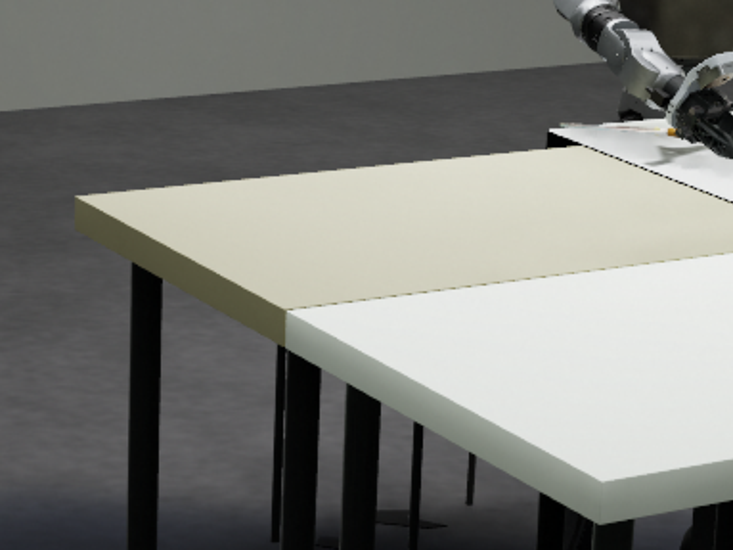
> What's the distance from my viewpoint to pixel (213, 219)? Reply in plain English.
The depth is 10.5 feet.
> is pixel (129, 524) more distant from the lens than pixel (278, 516)
True or false?
false
> How far is pixel (444, 468) from me, looking through this camera? Reply in plain English.
The camera is 15.3 feet from pixel (444, 468).
> how far away is pixel (39, 480) from the camera in this shot
Reply in plain English.
Roughly 14.9 feet from the viewpoint.
> Is it pixel (199, 533) or pixel (142, 393) that's farther from the camera? Reply in plain English.
The farther one is pixel (199, 533).
> Now find how far pixel (142, 393) is from pixel (213, 219). Reply in plain English.
About 0.8 feet.
